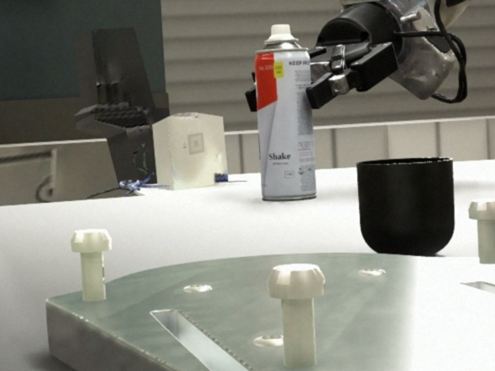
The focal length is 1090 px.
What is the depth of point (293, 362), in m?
0.279
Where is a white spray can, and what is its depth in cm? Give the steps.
Position in the image: (284, 180)
Edge pixels: (280, 24), (289, 201)
Span in the image = √((289 - 280)² + (201 - 24)²) = 177 px
Physical span ≈ 16.6 cm
Depth = focal length · physical span / span in the image = 1090 · 16.6 / 177 = 102.2 cm
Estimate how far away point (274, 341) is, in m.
0.306
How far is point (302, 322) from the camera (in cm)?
27.8
